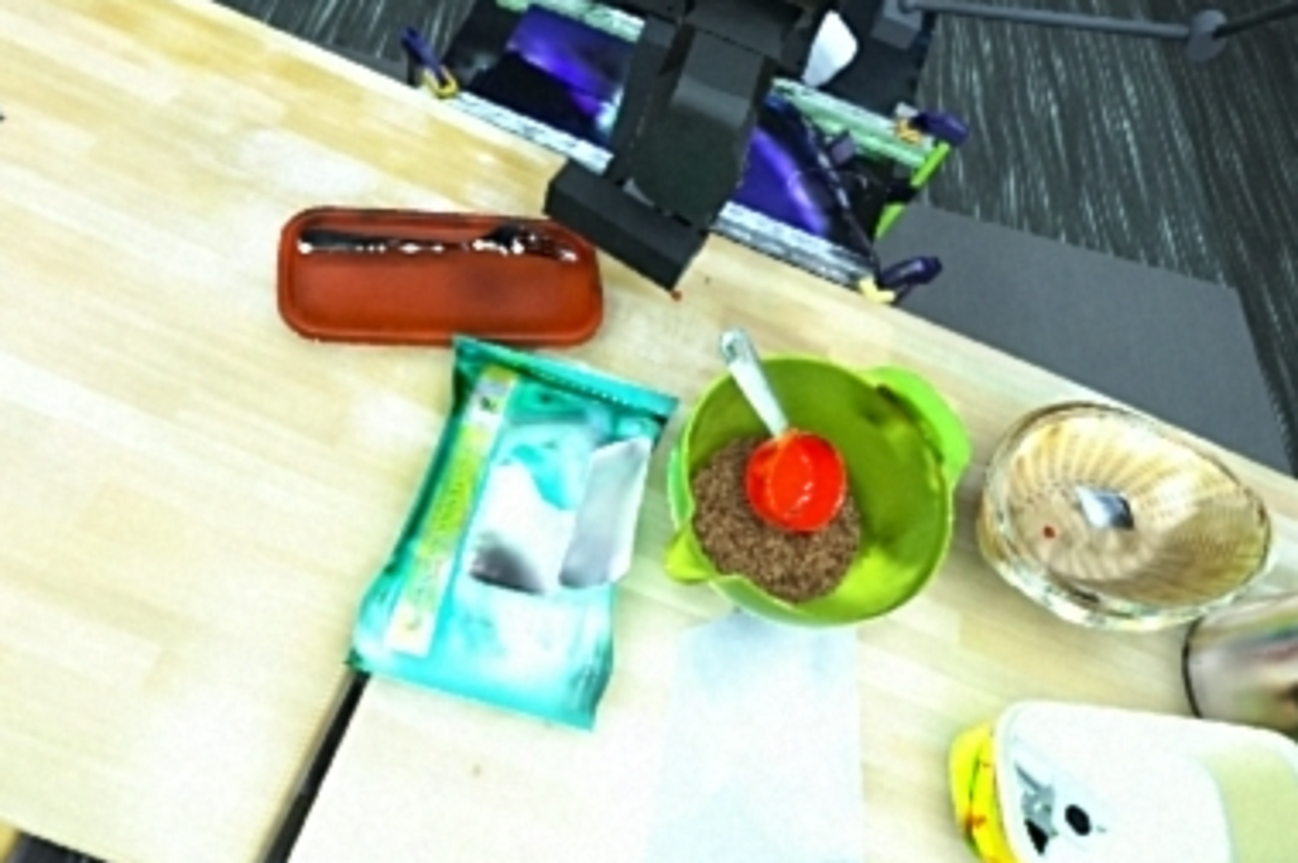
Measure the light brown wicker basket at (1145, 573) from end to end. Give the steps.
Real span ≈ 18.8 cm
Opposite edges: (990, 459), (1249, 589)
Apparent span = √((1249 - 990)² + (589 - 459)²) = 290 px
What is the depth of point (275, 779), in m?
0.435
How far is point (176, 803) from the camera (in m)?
0.421
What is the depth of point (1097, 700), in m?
0.567
